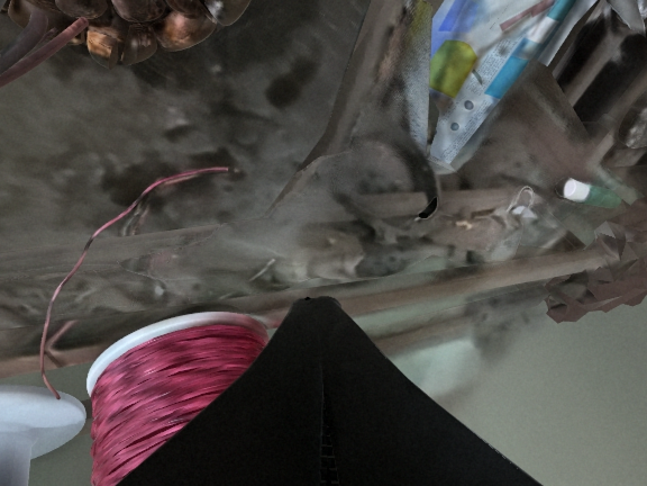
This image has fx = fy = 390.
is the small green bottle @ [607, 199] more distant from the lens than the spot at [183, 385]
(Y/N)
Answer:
Y
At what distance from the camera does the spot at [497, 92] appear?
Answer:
about 64.3 cm
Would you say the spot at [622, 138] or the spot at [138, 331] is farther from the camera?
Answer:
the spot at [622, 138]
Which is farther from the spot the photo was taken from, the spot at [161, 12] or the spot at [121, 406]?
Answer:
the spot at [121, 406]
